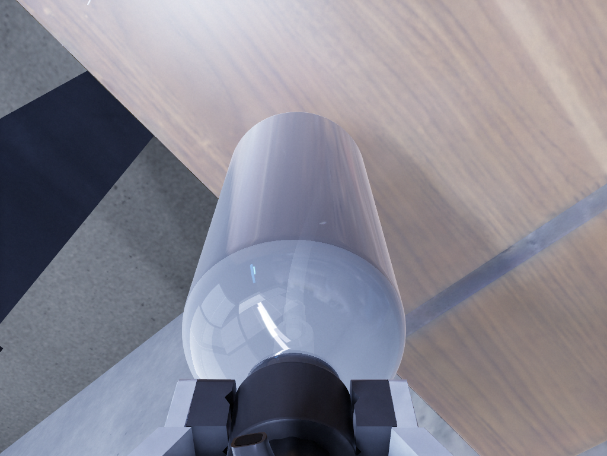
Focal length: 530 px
In this photo, of the point at (530, 133) and the point at (44, 431), the more distant one is the point at (44, 431).
From the camera's viewpoint, the closer of the point at (482, 424) and the point at (172, 206) is the point at (482, 424).
The camera sees the point at (361, 70) at a depth of 32.8 cm.
The point at (361, 70) and the point at (482, 424) sit about 33.3 cm from each other.
The vector from the point at (172, 206) to the point at (44, 431) has a length of 85.9 cm.
Of the point at (16, 157) and the point at (189, 282), the one sitting further away is the point at (189, 282).
